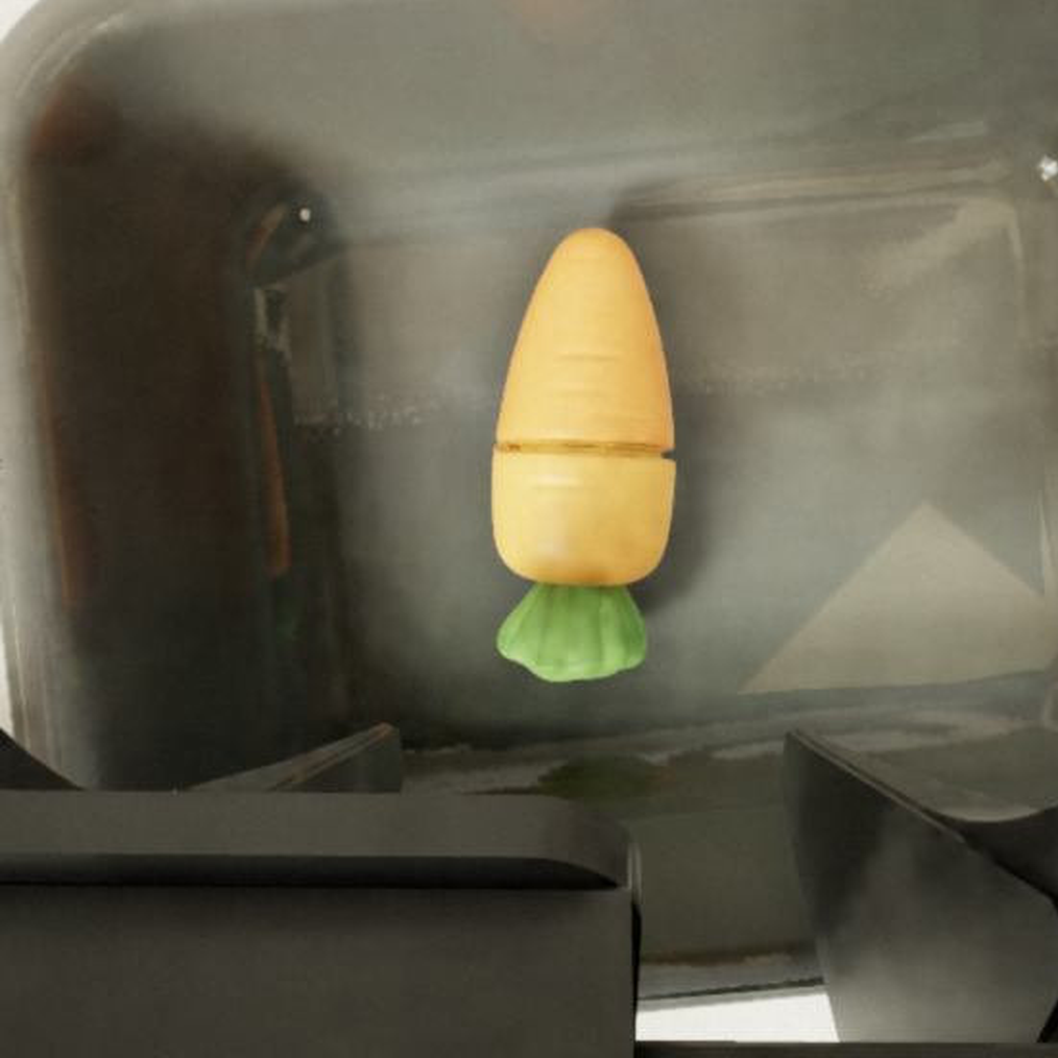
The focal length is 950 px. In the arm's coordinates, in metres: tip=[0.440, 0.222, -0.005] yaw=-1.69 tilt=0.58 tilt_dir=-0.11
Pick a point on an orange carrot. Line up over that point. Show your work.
Orange carrot: pixel (596, 350)
Spot straight below the gripper: (597, 668)
Gap right in the image ≈ 0.000 m
Gap up in the image ≈ 0.069 m
Image right, in the arm's axes = (cos(yaw), sin(yaw)) = (cos(-1.69), sin(-1.69)) = (-0.119, -0.993)
Image up, in the arm's axes = (-sin(yaw), cos(yaw)) = (0.993, -0.119)
Move = gap right × image right + gap up × image up = 0.000 × (-0.119, -0.993) + 0.069 × (0.993, -0.119) = (0.069, -0.008) m
Goal = tip + move = (0.440, 0.222) + (0.069, -0.008) = (0.509, 0.214) m
Distance to move = √(0.069² + (-0.008)²) = 0.069 m
Lined up to begin with (within 0.02 m)? 0.069 ≥ 0.02, so no
